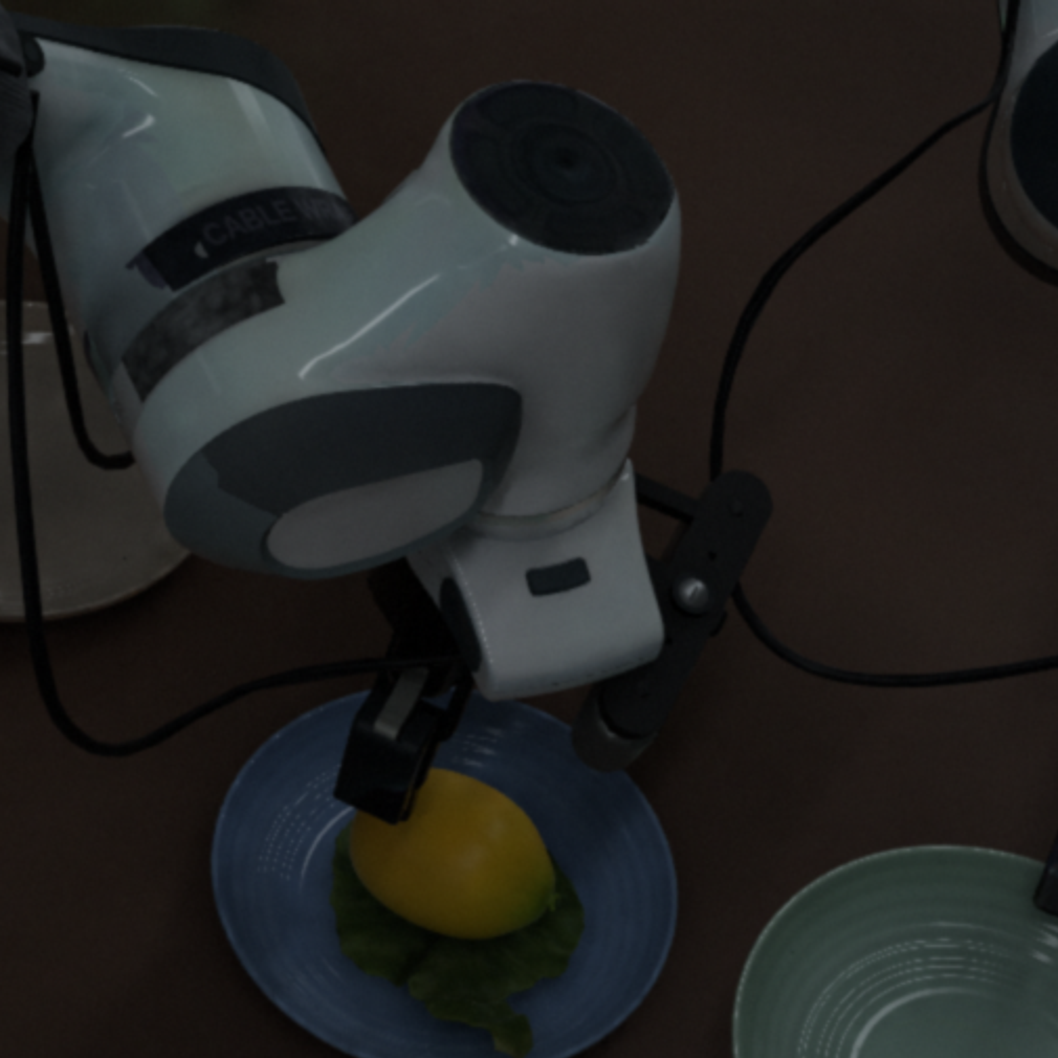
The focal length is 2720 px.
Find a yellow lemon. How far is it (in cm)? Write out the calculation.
Pixel: (495, 872)
Endpoints: (381, 901), (529, 818)
Apparent size = √((529 - 381)² + (901 - 818)²) = 170 px
Physical size ≈ 7.1 cm
Distance = focal length × physical size / apparent size = 2720 × 7.1 / 170 = 113.6 cm
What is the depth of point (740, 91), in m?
1.551
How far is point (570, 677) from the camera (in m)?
0.900
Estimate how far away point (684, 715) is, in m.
1.254
